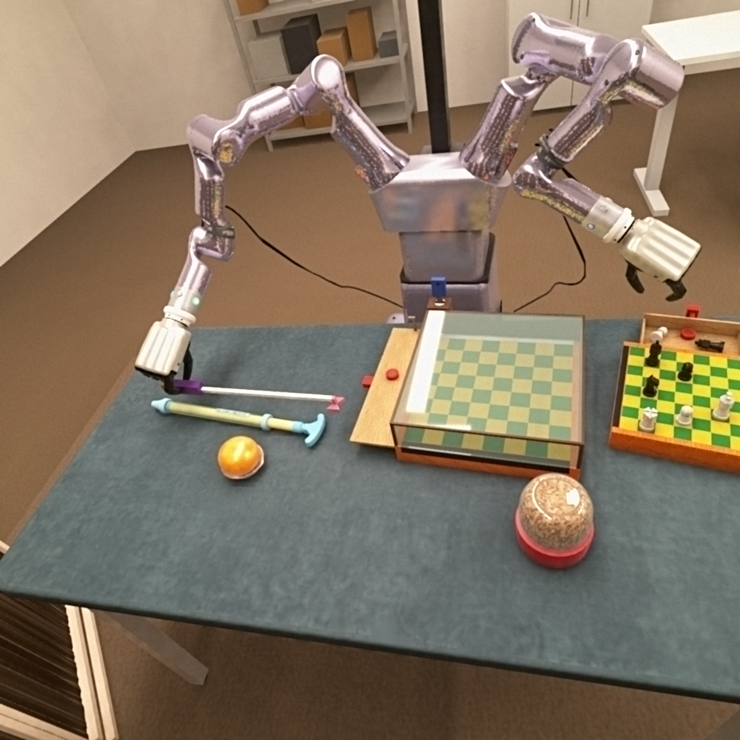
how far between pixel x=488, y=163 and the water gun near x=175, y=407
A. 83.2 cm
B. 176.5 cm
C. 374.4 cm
A. 83.2 cm
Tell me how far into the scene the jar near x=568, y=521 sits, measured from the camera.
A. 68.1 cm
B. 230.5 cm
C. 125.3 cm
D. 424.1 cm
A. 68.1 cm
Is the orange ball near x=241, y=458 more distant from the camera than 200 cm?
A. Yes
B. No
B. No
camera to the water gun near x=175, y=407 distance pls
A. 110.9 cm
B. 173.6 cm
A. 110.9 cm
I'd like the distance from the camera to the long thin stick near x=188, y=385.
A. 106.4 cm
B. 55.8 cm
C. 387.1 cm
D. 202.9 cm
A. 106.4 cm
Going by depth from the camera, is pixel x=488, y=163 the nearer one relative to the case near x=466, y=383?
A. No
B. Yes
A. No
